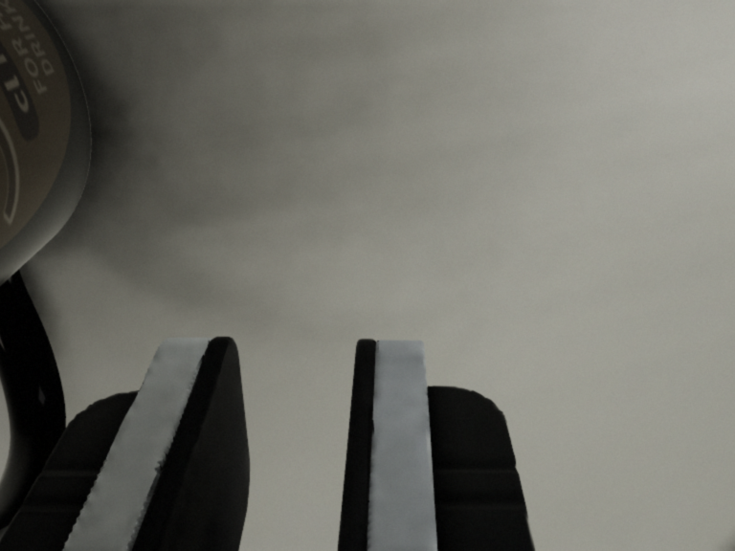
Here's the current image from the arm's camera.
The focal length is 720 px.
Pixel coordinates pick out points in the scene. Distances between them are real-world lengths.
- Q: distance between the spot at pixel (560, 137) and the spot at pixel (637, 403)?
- Approximately 3.3 in.
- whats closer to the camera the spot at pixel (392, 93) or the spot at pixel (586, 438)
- The spot at pixel (392, 93).
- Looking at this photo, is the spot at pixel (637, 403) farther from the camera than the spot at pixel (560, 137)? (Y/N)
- Y.
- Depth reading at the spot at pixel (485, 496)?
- Approximately 2.2 in.
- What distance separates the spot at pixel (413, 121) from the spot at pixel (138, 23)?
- Approximately 2.6 in.
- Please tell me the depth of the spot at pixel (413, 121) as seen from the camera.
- Approximately 6.8 in.
